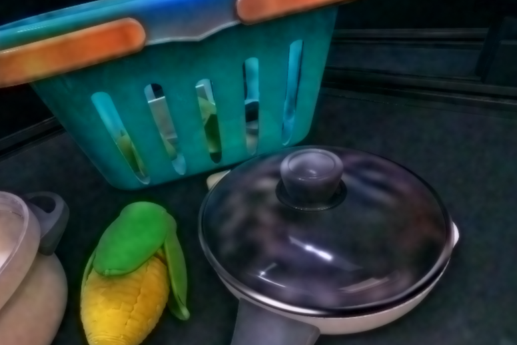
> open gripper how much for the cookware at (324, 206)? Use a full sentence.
The span of the cookware at (324, 206) from edge to edge is 75 mm.
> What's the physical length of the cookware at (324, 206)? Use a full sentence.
The length of the cookware at (324, 206) is about 111 mm.
